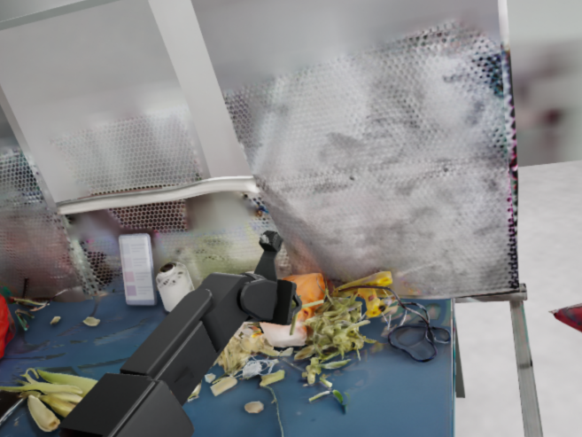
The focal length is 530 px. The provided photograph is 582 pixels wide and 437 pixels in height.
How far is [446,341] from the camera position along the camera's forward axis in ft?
2.874

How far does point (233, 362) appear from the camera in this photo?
37.92 inches

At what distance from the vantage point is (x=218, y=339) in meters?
0.699

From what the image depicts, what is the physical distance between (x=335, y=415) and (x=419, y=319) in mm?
250

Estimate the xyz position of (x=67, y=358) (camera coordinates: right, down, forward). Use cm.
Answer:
(-45.7, 28.7, 110.9)

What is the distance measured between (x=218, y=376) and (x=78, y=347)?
37.0 centimetres

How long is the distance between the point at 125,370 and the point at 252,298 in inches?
7.72

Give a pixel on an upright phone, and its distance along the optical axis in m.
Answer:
[141, 277], 1.208 m

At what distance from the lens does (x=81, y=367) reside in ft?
3.507

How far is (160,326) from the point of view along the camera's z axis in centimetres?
66.3

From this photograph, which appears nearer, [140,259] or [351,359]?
[351,359]

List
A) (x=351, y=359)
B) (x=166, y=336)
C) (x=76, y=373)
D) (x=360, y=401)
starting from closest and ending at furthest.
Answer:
(x=166, y=336), (x=360, y=401), (x=351, y=359), (x=76, y=373)

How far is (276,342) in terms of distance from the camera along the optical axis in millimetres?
960

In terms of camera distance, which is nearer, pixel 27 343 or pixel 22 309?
pixel 27 343

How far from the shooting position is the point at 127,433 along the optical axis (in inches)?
20.56

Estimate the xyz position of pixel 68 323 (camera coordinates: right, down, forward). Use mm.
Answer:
(-508, 240, 1237)

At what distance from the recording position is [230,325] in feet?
2.343

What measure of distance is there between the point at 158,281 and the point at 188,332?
0.526 metres
